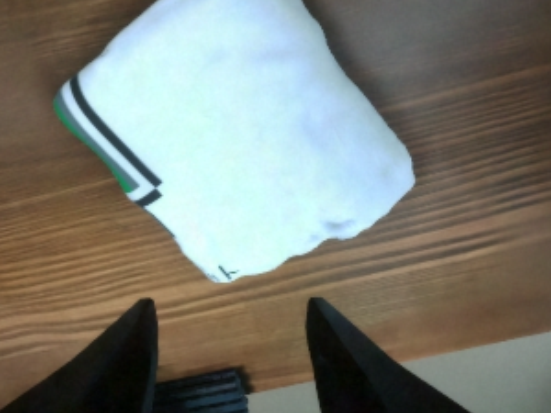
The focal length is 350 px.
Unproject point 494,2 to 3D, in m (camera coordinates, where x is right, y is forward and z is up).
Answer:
(0.123, 0.226, 0.114)

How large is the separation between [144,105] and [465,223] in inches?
10.17

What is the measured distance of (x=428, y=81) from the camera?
241 mm

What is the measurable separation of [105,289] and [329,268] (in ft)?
0.641

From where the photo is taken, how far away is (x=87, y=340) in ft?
1.005

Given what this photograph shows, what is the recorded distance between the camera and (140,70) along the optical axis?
18.6 cm

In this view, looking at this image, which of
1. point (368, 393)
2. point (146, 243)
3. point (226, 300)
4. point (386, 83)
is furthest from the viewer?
point (226, 300)

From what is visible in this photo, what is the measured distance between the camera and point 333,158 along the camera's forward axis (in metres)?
0.212

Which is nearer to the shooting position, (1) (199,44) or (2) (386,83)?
(1) (199,44)

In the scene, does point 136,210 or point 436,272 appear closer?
point 136,210

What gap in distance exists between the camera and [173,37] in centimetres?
18.2

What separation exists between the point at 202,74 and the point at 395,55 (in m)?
0.121

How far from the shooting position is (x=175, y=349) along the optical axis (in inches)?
12.82

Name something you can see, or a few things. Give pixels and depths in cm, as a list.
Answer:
- folded white cloth [182, 122]: 19.6 cm

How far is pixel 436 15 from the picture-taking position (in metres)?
0.224

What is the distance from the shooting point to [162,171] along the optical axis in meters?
0.204

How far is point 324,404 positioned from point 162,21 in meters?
0.186

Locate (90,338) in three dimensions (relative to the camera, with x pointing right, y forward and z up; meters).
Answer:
(-0.181, 0.306, -0.130)
